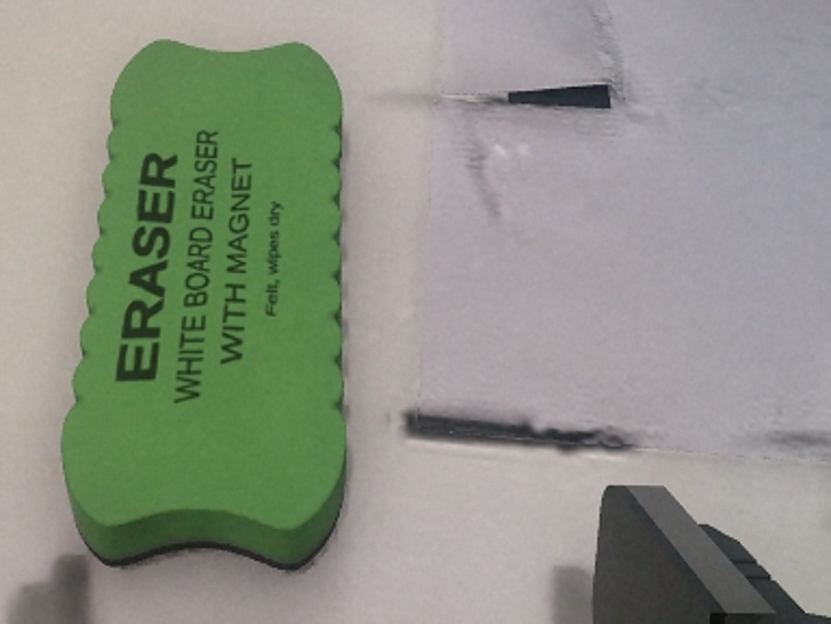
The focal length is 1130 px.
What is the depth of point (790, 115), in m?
0.285
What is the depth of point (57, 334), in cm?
24.3
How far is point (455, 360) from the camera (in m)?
0.242
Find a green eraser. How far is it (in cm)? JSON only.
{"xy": [200, 265], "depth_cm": 23.3}
